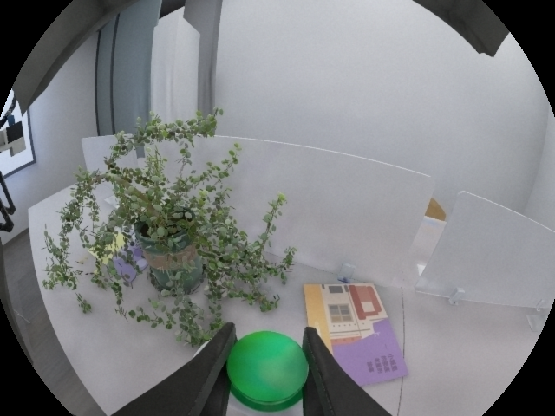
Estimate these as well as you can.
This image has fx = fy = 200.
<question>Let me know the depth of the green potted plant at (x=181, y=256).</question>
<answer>0.369 metres</answer>
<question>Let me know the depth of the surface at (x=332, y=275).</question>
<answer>0.500 metres</answer>
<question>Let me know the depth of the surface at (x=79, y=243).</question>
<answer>0.478 metres</answer>
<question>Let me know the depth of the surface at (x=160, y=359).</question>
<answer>0.257 metres</answer>
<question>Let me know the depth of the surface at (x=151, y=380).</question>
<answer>0.212 metres</answer>
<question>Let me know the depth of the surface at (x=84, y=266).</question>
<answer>0.400 metres</answer>
